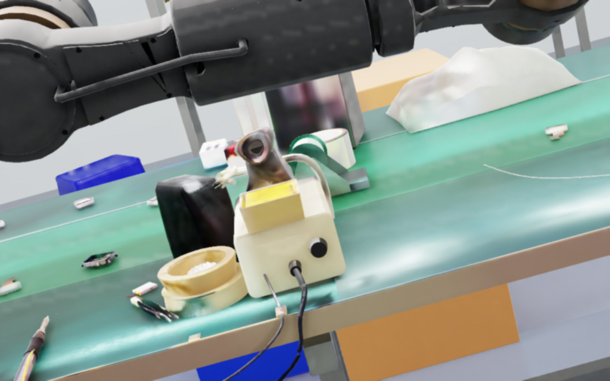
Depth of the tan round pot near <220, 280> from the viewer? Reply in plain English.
Roughly 101.1 cm from the viewpoint.
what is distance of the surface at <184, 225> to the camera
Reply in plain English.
Maybe 113.1 cm.
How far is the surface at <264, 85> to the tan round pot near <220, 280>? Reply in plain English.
48.9 cm
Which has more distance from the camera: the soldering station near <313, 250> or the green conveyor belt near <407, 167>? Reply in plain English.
The green conveyor belt is further.
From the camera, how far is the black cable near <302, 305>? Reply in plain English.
Estimated at 92.8 cm.
